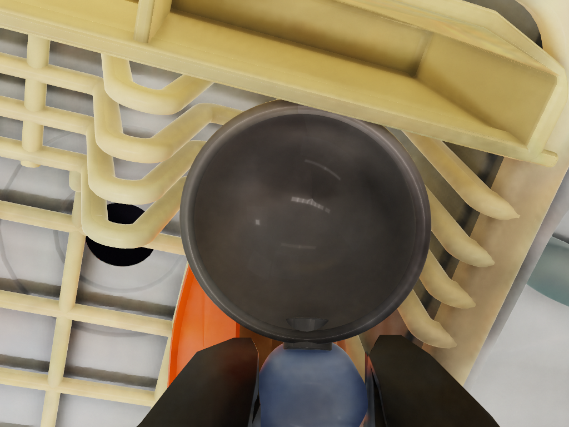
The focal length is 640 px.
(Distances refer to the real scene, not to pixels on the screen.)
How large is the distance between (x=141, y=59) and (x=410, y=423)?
58 mm

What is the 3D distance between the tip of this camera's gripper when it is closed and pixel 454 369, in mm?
26

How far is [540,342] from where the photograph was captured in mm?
199

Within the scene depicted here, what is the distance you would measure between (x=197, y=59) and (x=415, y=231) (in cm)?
3.9

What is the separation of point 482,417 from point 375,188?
0.039 metres

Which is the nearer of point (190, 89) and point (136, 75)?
point (190, 89)

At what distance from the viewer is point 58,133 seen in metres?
0.148

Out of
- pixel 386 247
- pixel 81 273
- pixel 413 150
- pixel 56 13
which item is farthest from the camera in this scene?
pixel 81 273

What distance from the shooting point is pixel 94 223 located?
0.355 ft

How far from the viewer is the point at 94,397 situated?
0.572 feet

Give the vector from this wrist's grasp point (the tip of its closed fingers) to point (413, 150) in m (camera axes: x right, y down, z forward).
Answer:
(0.023, -0.045, 0.023)

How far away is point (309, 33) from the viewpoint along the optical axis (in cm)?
12.2

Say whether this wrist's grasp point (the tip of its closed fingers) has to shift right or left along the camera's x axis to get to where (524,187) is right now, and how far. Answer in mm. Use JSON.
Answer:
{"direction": "right", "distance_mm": 32}

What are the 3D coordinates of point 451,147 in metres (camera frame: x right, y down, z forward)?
(0.031, -0.012, 0.117)

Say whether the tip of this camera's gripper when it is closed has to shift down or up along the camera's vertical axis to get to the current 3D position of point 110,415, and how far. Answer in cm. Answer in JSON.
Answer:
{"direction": "down", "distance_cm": 2.8}

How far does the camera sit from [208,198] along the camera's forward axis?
0.102m

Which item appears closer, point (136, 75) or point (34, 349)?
point (136, 75)

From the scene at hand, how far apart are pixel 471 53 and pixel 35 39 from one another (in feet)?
0.258

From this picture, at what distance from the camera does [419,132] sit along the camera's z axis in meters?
0.089

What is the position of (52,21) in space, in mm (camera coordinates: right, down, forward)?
(-29, -24, 79)

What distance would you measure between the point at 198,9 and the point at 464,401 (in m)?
0.082

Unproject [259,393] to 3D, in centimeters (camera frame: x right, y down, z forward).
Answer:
(-0.4, 2.9, 10.1)

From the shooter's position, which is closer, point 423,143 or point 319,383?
point 319,383

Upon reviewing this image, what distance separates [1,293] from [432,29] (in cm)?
12.0

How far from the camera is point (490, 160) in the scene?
0.348 ft

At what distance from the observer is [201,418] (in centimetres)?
8.1

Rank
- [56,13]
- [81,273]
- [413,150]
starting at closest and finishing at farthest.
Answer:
[56,13] < [413,150] < [81,273]
